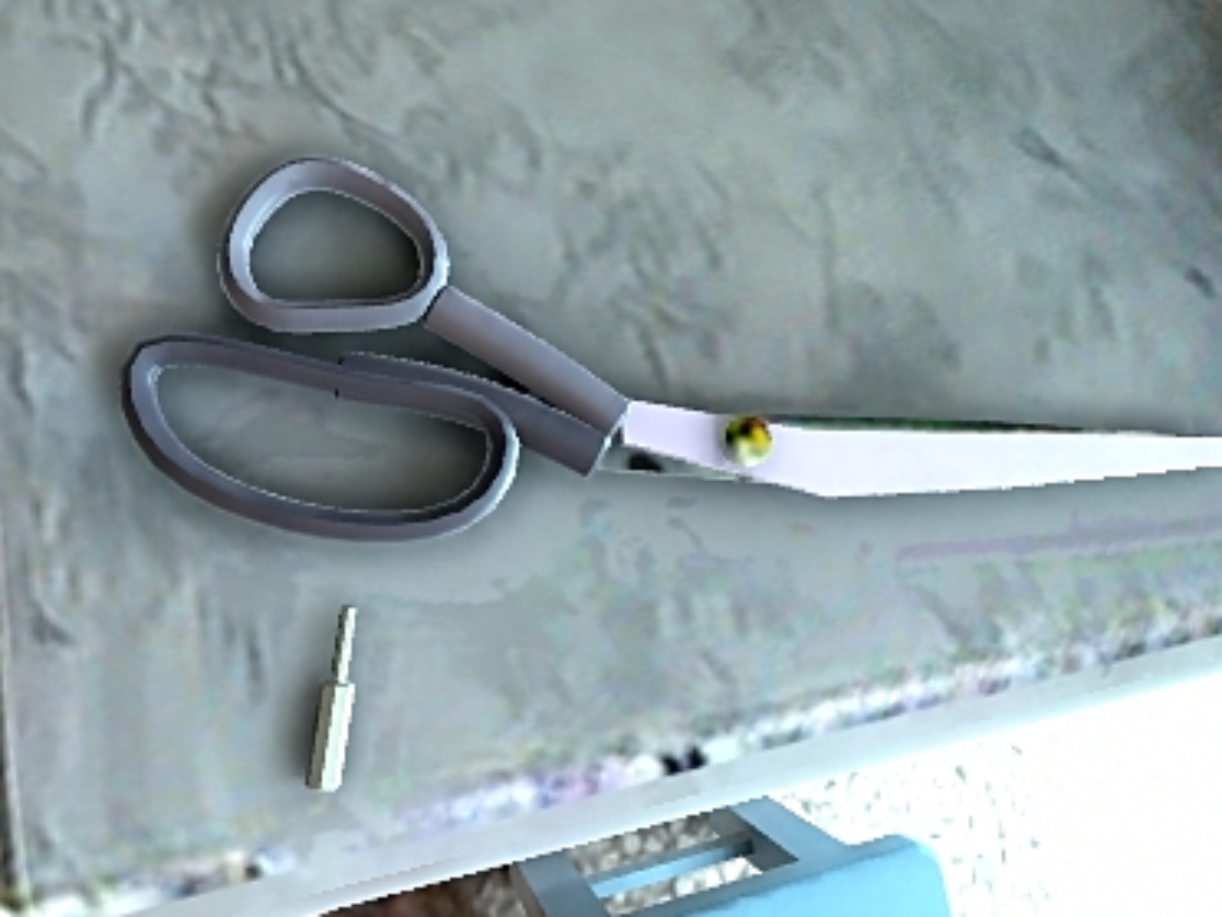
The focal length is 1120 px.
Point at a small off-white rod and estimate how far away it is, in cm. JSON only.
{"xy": [320, 751], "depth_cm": 26.9}
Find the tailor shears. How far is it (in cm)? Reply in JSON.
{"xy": [1010, 458], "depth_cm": 33.6}
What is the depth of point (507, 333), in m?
0.297
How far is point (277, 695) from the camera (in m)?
0.276
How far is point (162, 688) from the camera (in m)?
0.269
